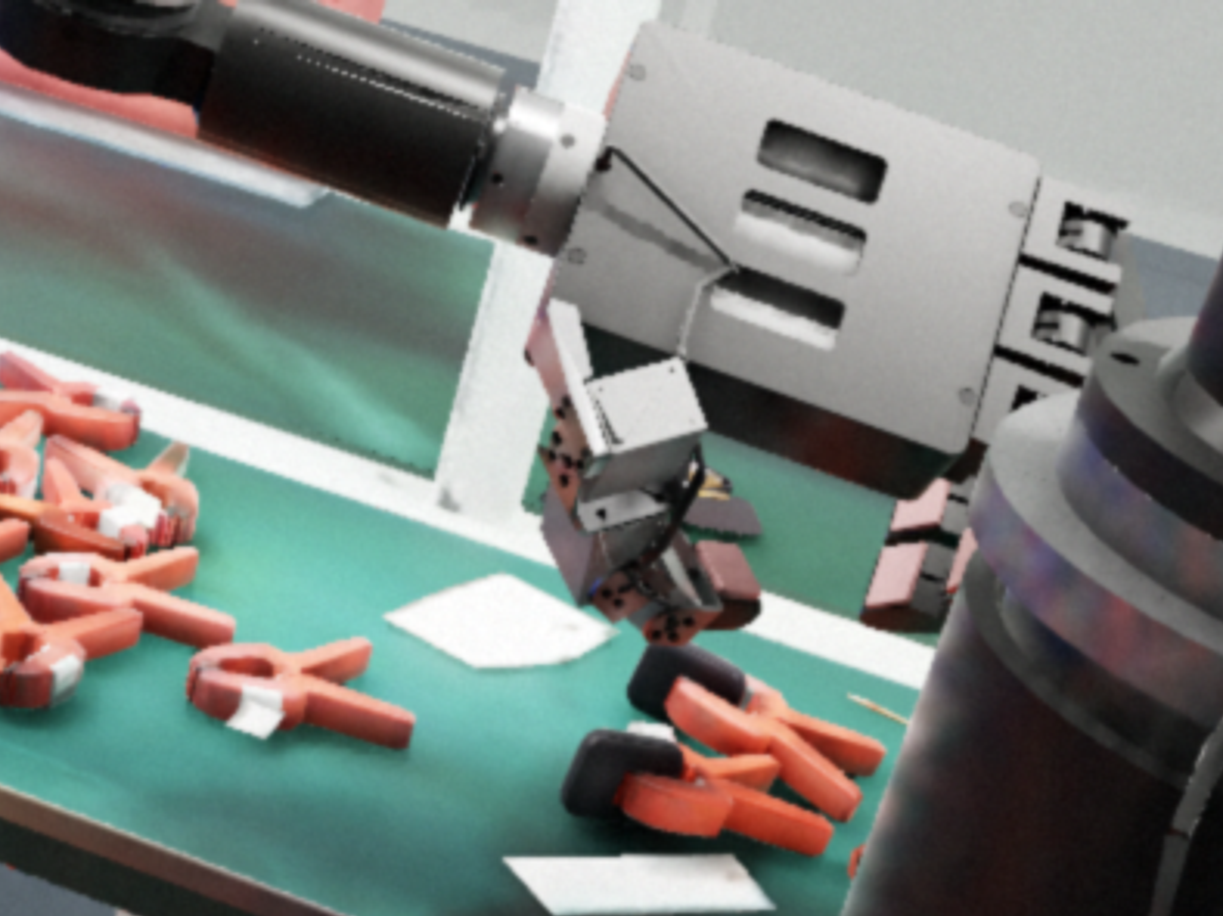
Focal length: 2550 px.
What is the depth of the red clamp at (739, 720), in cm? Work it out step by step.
Real span ≈ 7.1 cm
Endpoints: (674, 687), (846, 776)
Span in pixels = √((846 − 674)² + (776 − 687)²) = 194 px
Depth = focal length × real span ÷ span in pixels = 2550 × 7.1 ÷ 194 = 93.3 cm
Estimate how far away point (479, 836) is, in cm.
88.4
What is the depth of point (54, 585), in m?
0.949
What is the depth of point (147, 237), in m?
1.350
